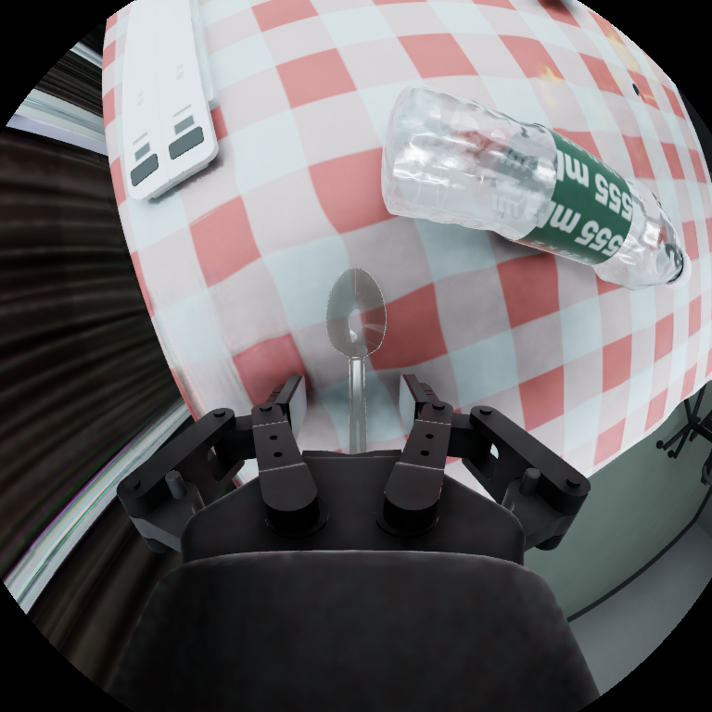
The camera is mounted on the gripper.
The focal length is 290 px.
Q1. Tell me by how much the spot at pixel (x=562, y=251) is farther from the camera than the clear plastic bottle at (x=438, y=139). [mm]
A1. 30 millimetres

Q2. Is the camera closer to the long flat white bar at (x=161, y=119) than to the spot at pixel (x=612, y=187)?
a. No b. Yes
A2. a

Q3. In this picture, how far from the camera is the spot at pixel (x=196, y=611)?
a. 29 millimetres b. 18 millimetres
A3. b

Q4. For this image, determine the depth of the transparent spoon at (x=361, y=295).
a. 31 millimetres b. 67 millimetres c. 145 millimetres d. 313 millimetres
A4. c

